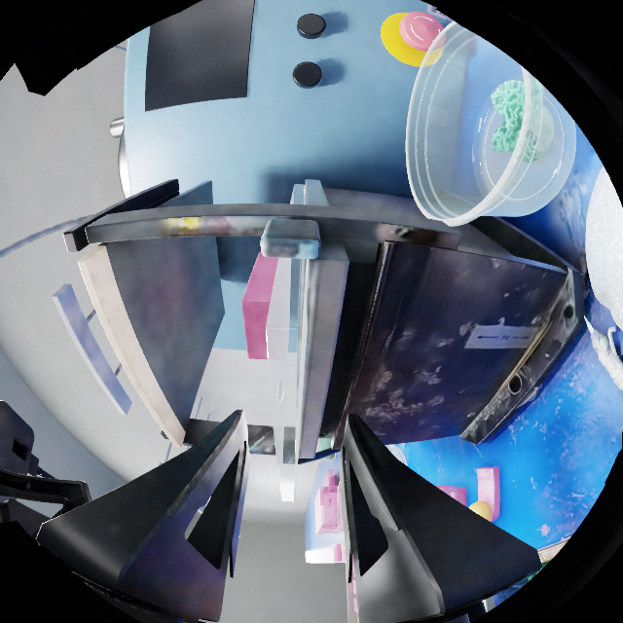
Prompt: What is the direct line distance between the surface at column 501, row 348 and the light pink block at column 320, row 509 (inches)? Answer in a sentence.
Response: The distance is about 22.2 inches.

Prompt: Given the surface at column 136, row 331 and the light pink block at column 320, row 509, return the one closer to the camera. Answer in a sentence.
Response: The surface at column 136, row 331 is nearer.

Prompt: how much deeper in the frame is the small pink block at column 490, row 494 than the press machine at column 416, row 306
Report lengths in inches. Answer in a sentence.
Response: The small pink block at column 490, row 494 sits 1.2 inches further back.

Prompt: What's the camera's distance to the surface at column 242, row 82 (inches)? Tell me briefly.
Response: Close to 6.3 inches.

